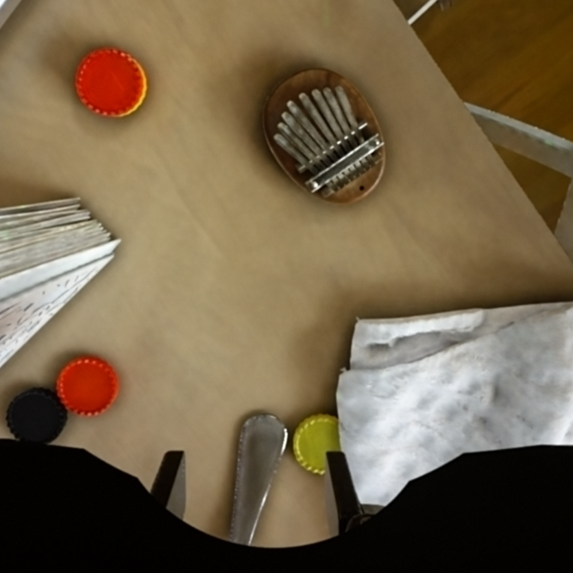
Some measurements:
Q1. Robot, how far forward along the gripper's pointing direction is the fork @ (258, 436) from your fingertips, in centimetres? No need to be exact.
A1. 9 cm

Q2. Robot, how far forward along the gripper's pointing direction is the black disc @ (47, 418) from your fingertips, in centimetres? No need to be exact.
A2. 9 cm

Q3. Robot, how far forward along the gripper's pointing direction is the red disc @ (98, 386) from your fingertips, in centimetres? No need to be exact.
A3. 9 cm

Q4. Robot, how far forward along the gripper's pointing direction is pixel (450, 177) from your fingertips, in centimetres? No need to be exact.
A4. 9 cm

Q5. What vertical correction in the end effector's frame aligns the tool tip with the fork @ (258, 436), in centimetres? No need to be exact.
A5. 4 cm down

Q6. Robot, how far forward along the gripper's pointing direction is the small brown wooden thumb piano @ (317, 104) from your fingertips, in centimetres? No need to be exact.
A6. 8 cm

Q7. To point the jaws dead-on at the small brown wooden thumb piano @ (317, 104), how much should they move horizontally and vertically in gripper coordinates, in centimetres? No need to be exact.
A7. 3 cm right / 14 cm up

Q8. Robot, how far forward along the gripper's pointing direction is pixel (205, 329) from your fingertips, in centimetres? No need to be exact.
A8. 10 cm

